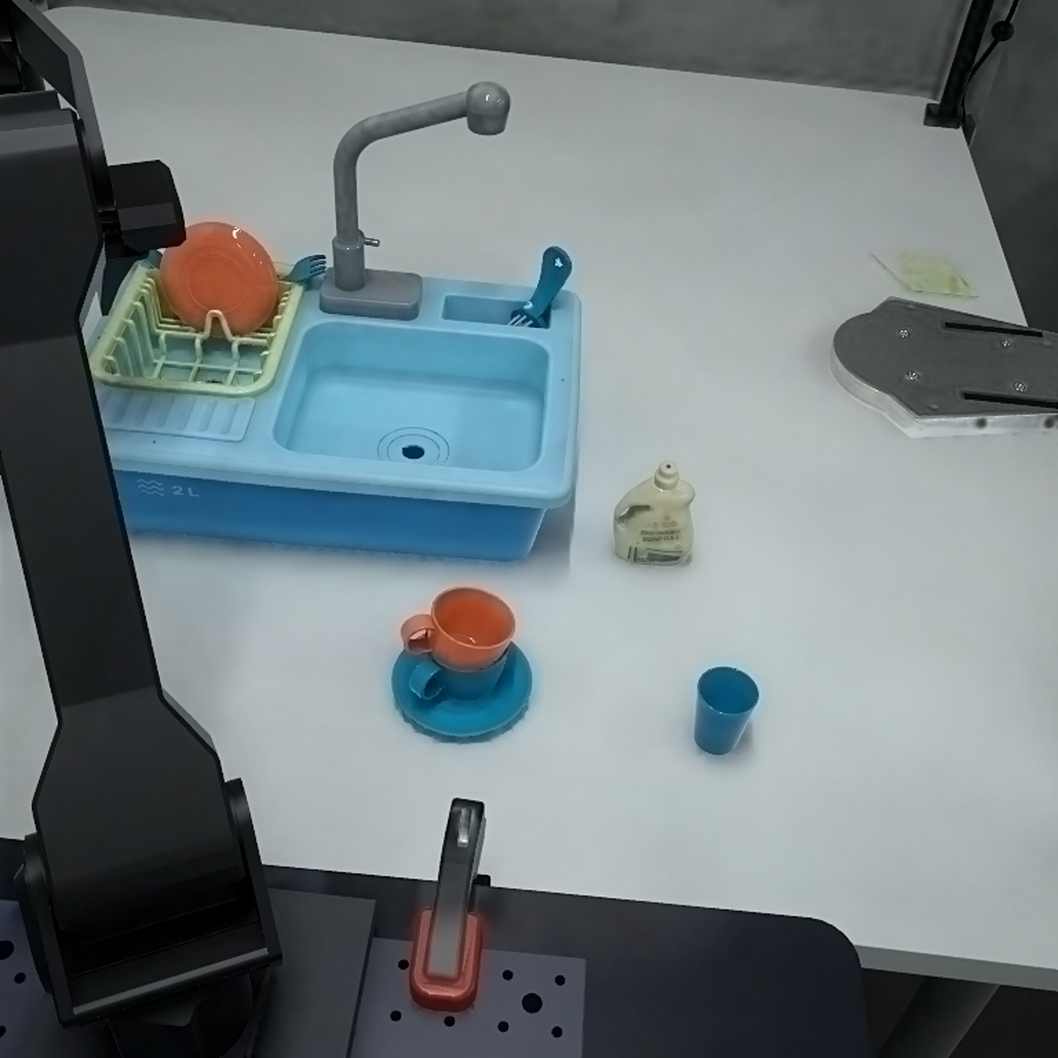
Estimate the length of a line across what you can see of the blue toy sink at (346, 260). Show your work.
True size ~ 28.2 cm
Edges: (328, 490), (358, 122)
Apparent size = sqrt((358 - 328)**2 + (490 - 122)**2) = 369 px
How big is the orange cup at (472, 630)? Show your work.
True size ~ 6.0 cm
Edges: (423, 614), (509, 642)
Apparent size = sqrt((509 - 423)**2 + (642 - 614)**2) = 90 px
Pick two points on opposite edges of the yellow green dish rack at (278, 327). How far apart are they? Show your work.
True size ~ 14.3 cm
Edges: (108, 321), (287, 342)
Apparent size = sqrt((287 - 108)**2 + (342 - 321)**2) = 180 px
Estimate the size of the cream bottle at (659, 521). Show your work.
True size ~ 6.2 cm
Edges: (613, 520), (694, 522)
Apparent size = sqrt((694 - 613)**2 + (522 - 520)**2) = 81 px
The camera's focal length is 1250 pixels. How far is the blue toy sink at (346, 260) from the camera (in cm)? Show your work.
Distance = focal length * true size / apparent size = 1250 * 28.2 / 369 = 95.5 cm
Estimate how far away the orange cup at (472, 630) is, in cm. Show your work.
Distance = focal length * true size / apparent size = 1250 * 6.0 / 90 = 83.3 cm
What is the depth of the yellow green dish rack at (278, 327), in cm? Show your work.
Distance = focal length * true size / apparent size = 1250 * 14.3 / 180 = 99.3 cm
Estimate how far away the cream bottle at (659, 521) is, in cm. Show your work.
Distance = focal length * true size / apparent size = 1250 * 6.2 / 81 = 95.7 cm
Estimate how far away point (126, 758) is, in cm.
46.6
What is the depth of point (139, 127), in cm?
143.5
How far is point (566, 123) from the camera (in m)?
1.509
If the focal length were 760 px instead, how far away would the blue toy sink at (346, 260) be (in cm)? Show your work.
Distance = focal length * true size / apparent size = 760 * 28.2 / 369 = 58.1 cm
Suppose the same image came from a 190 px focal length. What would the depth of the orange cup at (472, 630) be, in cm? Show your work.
Distance = focal length * true size / apparent size = 190 * 6.0 / 90 = 12.7 cm
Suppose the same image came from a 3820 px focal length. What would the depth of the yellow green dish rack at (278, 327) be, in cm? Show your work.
Distance = focal length * true size / apparent size = 3820 * 14.3 / 180 = 303.5 cm
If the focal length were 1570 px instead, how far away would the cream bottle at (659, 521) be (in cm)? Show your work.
Distance = focal length * true size / apparent size = 1570 * 6.2 / 81 = 120.2 cm
